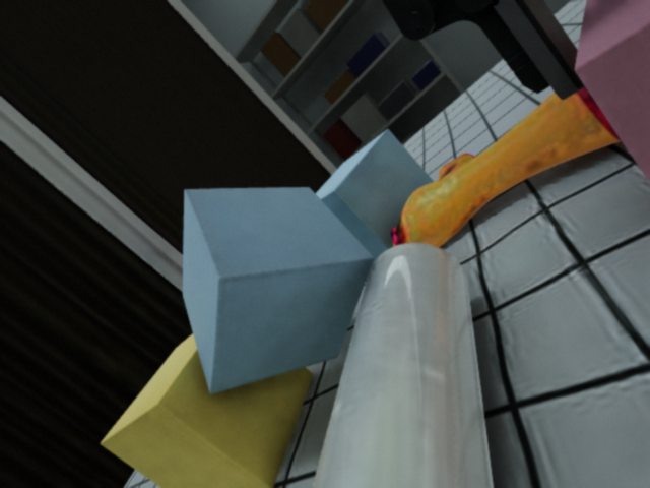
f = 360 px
(1) Depth of the blue foam cube seen at x=246, y=279 from the viewer?
Solution: That's 5.4 inches.
(2) How far does the spot at x=253, y=338 lie from the point of view of this shot?
Solution: 6.3 inches or so.
(3) Depth order question: does the plastic wrap roll seen at x=407, y=394 come after the spot at x=289, y=198 going away from the camera?
Solution: no
(4) How far does the camera sit from the spot at x=248, y=145?
Solution: Approximately 36.6 inches.
(5) What's the camera-distance offset of the spot at x=86, y=469 beyond the spot at x=635, y=261?
Solution: Around 22.8 inches, I think.
(6) Work out how far the plastic wrap roll seen at x=407, y=394 is from the blue foam cube seen at x=246, y=279.
Solution: Looks like 2.8 inches.
(7) Depth ordering question: the spot at x=527, y=172 in front of the spot at x=575, y=256 relative to the camera?
Solution: no
(8) need distance the spot at x=575, y=256 to the spot at x=86, y=469
Solution: I get 35.2 inches.
